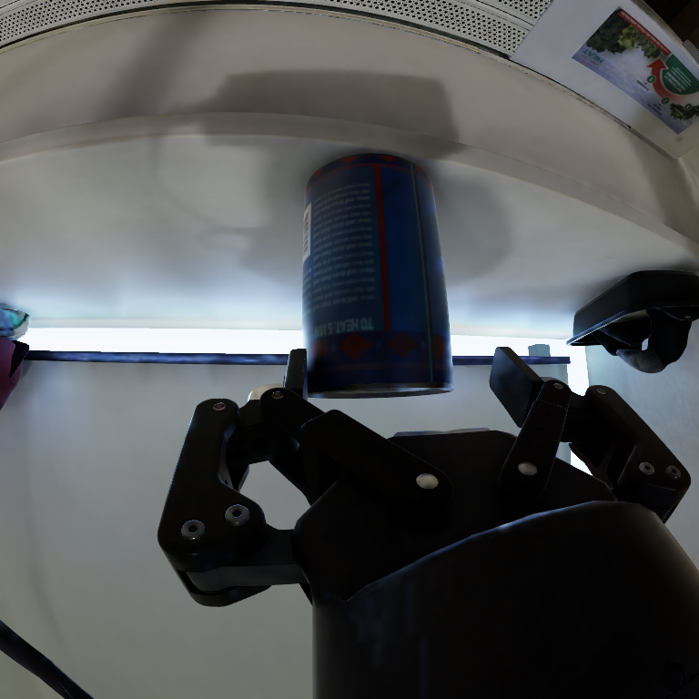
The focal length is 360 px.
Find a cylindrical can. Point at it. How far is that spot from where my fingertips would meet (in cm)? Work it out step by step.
Where the fingertips would meet: pixel (398, 353), depth ≈ 17.3 cm
Cylindrical can: pixel (377, 331), depth ≈ 14.2 cm
Forward = object depth − fingertip depth = 14.2 − 17.3 = -3.1 cm
Right of the fingertips ≈ -1.3 cm
Down from the fingertips ≈ -0.9 cm
Total distance = √(forward² + right² + down²) = √((-3.1)² + (-1.3)² + (-0.9)²) = 3.5 cm
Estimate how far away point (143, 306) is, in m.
0.380
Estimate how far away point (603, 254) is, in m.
0.258
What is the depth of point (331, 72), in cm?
18.4
